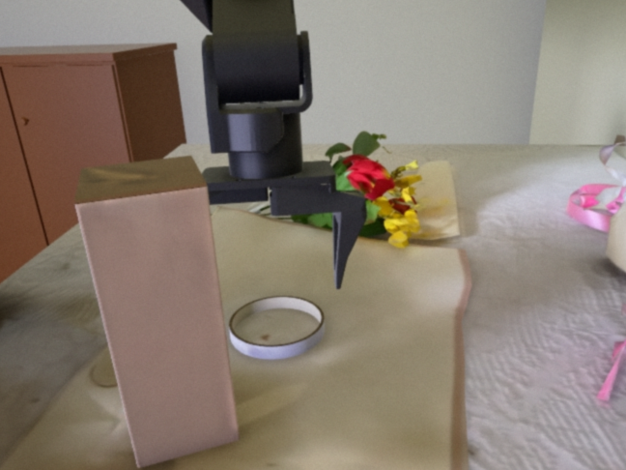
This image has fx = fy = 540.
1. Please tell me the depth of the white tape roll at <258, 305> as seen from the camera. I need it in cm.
48.5 centimetres
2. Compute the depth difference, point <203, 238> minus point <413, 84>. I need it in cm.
-164.3 centimetres
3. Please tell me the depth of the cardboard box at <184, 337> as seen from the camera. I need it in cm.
30.3 centimetres
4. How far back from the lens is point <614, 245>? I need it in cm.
53.8 centimetres
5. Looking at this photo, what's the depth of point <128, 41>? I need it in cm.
209.0 centimetres
